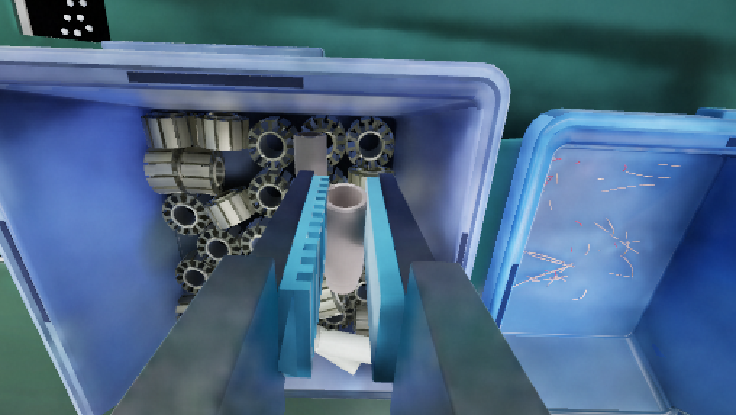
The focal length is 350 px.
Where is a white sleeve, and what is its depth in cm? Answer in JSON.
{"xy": [349, 351], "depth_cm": 14.5}
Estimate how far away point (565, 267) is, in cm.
15.7
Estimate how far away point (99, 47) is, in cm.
12.1
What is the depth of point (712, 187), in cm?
14.1
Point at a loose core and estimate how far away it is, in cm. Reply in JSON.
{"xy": [212, 135], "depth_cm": 11.5}
